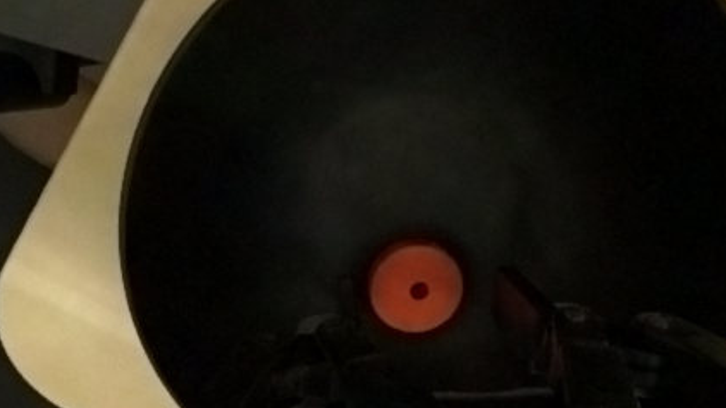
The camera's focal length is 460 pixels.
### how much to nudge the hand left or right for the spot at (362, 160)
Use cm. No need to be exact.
2 centimetres left

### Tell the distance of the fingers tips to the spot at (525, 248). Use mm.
47 millimetres

